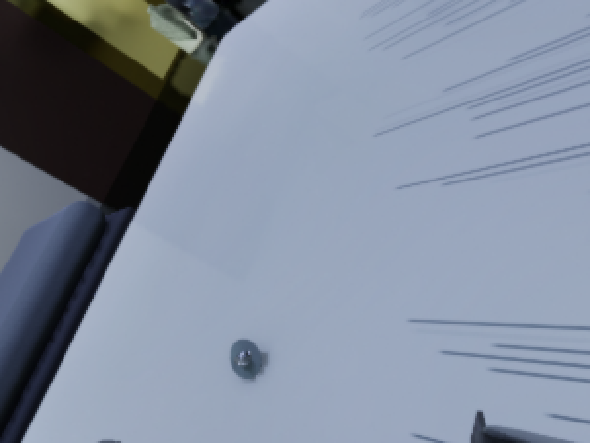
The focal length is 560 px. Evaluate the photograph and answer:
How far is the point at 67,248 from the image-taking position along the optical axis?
1438 millimetres

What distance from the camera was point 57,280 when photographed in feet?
4.634

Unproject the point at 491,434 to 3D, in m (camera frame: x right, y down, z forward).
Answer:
(0.023, 0.027, 0.076)

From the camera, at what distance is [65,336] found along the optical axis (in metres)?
1.352

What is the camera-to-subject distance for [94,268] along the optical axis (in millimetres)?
1438

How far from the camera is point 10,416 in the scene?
1333 millimetres

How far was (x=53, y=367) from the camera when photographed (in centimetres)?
132.5

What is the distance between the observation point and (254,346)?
0.339m

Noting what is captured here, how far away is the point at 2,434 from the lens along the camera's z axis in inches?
52.16

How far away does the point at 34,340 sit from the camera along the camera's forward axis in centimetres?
136.0
